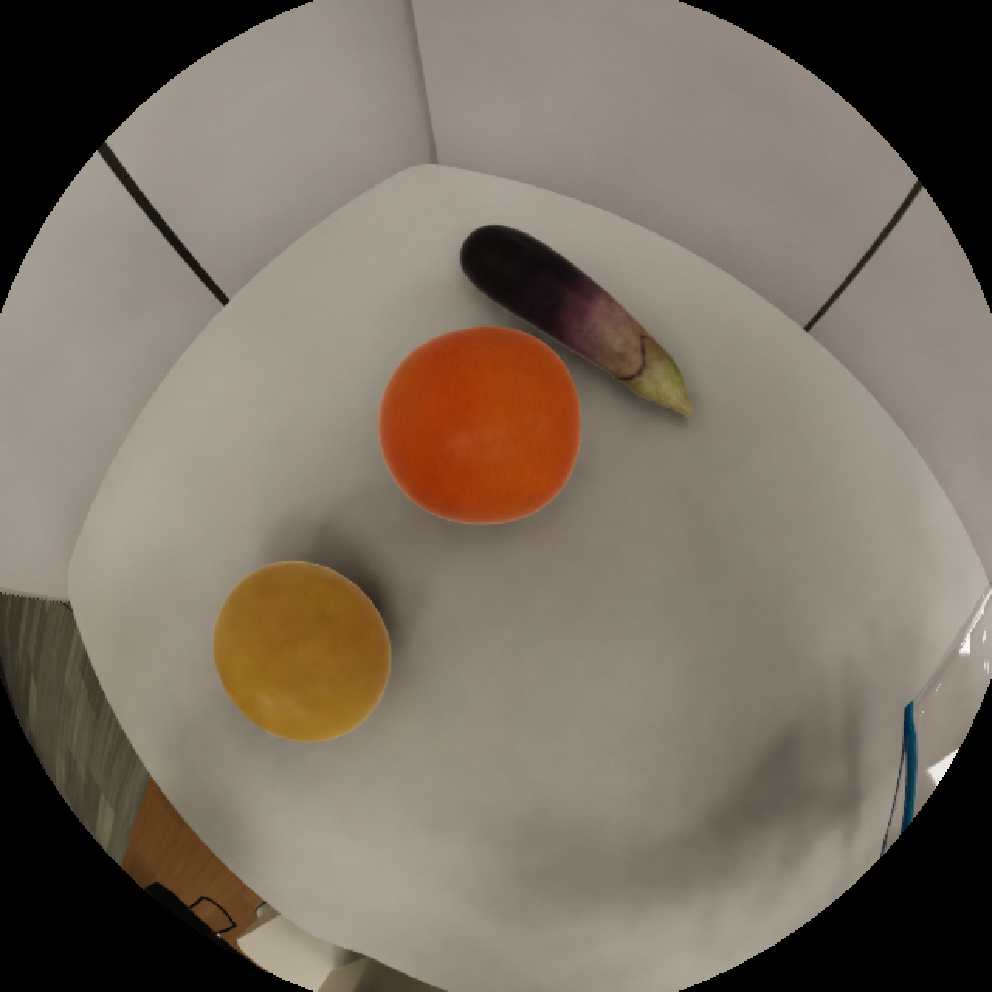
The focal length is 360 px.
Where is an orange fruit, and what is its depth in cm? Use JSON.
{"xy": [473, 391], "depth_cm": 10.1}
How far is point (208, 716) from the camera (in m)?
0.145
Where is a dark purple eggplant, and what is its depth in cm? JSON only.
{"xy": [572, 293], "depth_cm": 15.6}
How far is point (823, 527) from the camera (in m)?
0.154
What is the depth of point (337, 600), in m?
0.120
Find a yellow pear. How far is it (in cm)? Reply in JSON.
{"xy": [284, 657], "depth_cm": 9.1}
